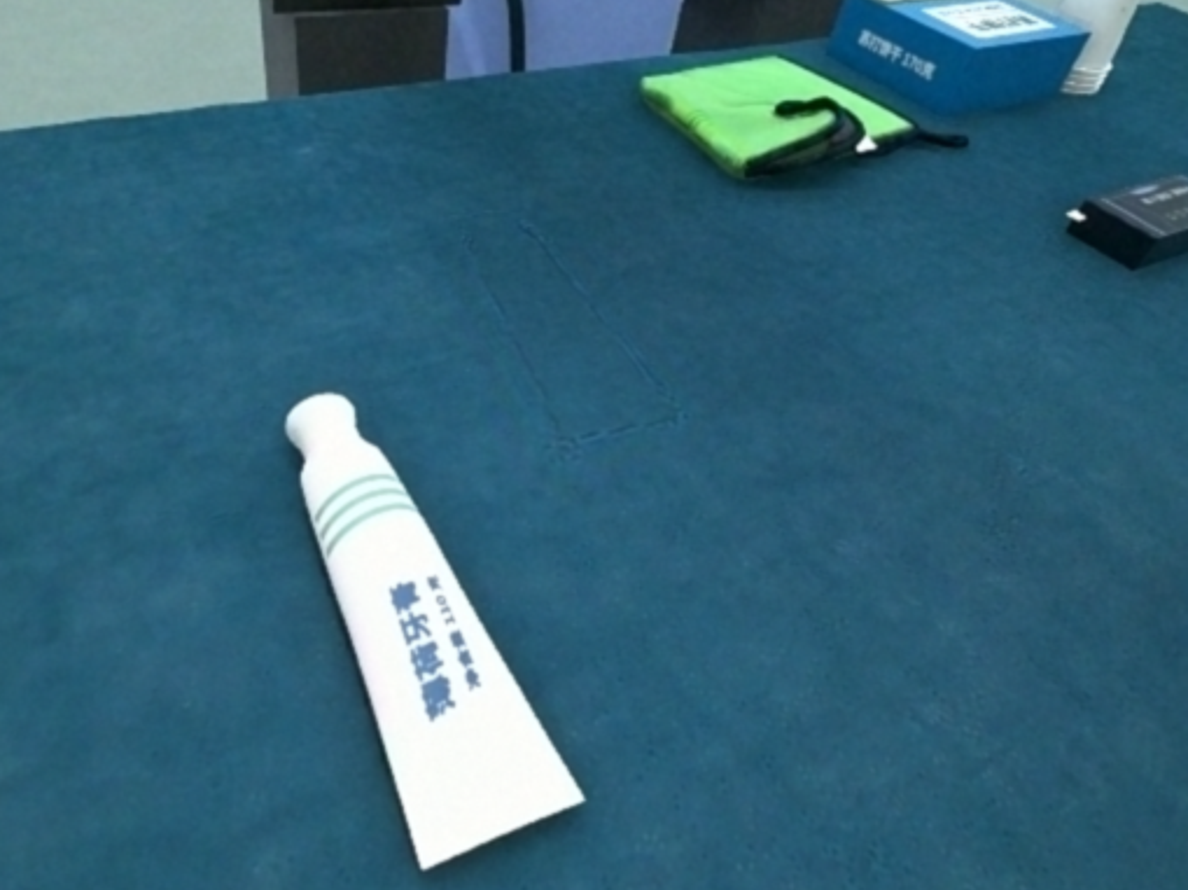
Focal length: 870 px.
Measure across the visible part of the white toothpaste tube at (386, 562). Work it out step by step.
Actual span ~ 17.2 cm
Opposite edges: (321, 411), (503, 833)
Span in the image = sqrt((503 - 321)**2 + (833 - 411)**2) = 460 px
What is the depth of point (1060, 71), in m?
0.762
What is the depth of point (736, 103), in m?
0.634
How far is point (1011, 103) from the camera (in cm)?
75.8
